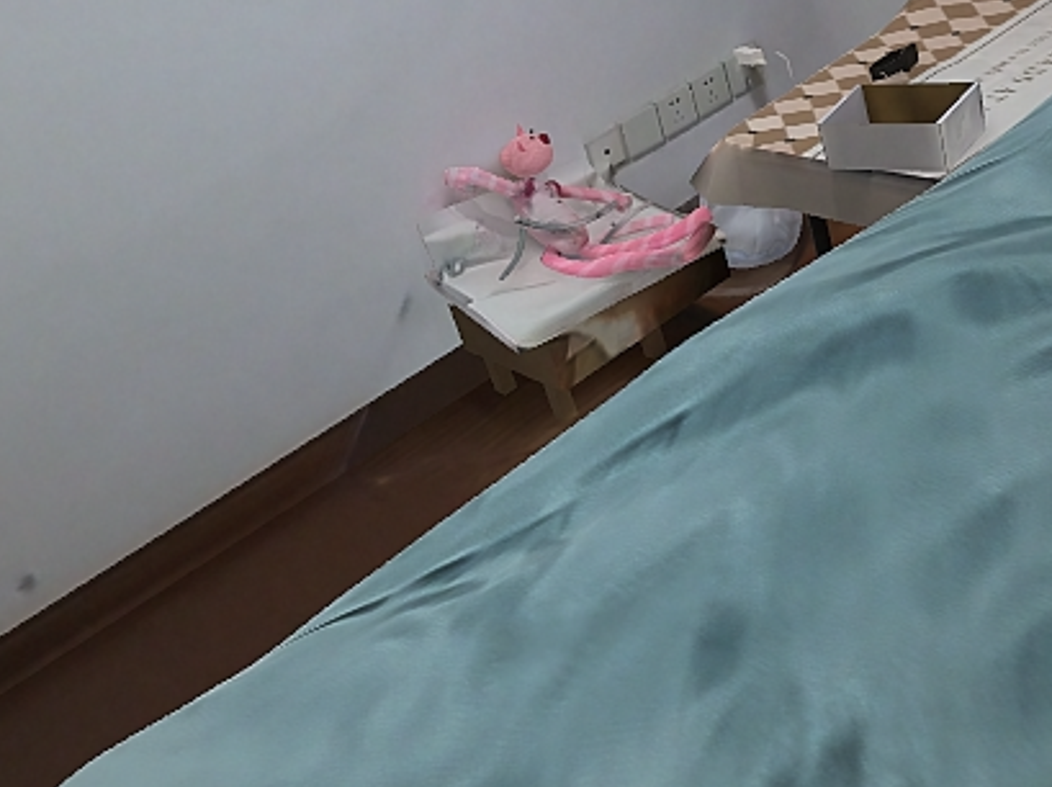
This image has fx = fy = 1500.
Query: How long is the white box? Use feet.
Result: 0.7
Query: Need to know the nearer one: the pink plush toy @ (569, 240) or the white box.
Result: white box
